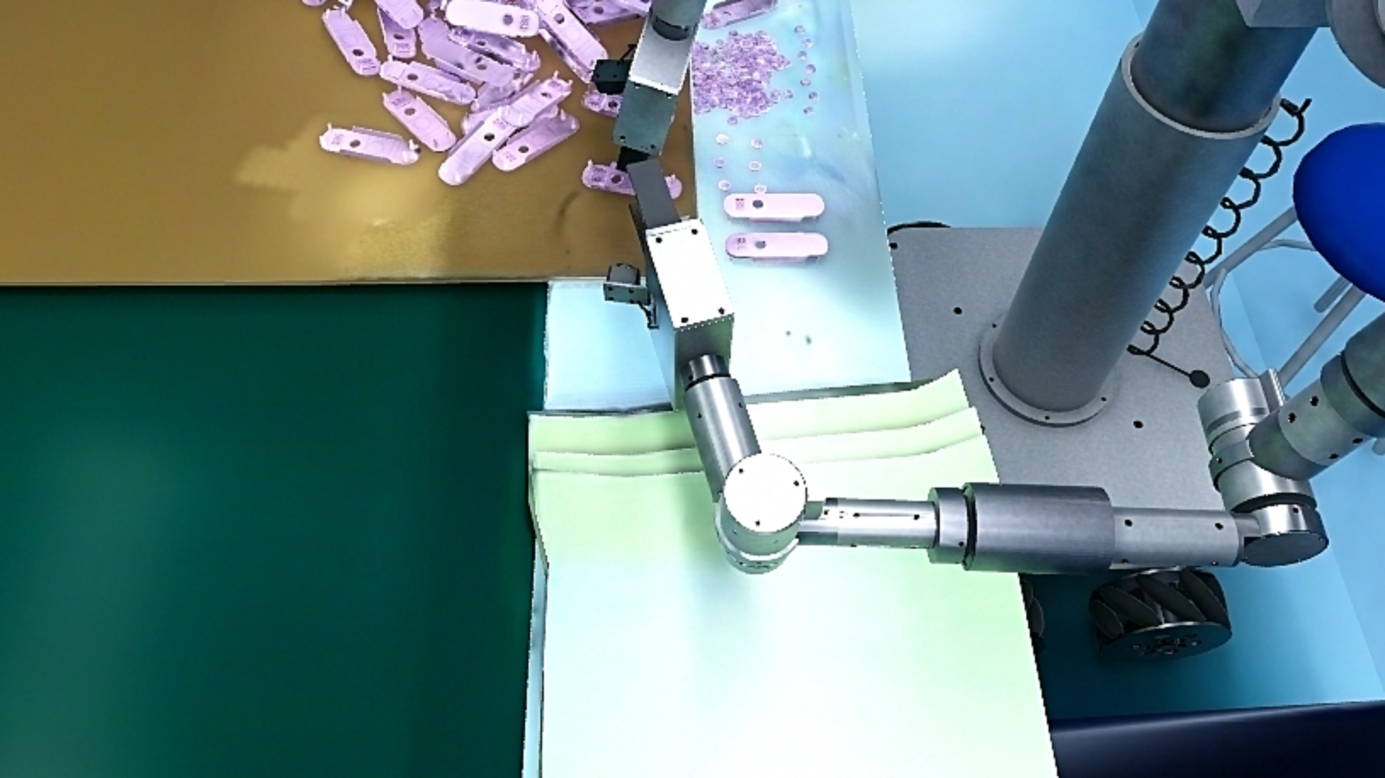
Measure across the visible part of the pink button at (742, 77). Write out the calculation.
Physical size: about 8.4 cm
Opposite edges: (691, 77), (771, 77)
Size in pixels = 771 - 691 = 80 px
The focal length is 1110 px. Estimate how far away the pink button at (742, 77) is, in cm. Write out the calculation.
Depth = focal length * physical size / size in pixels = 1110 * 8.4 / 80 = 116.5 cm
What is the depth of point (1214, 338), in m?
1.59
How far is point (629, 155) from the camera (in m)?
1.03
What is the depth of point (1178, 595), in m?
1.47
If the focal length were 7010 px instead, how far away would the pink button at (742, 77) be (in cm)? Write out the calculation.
Depth = focal length * physical size / size in pixels = 7010 * 8.4 / 80 = 736.0 cm
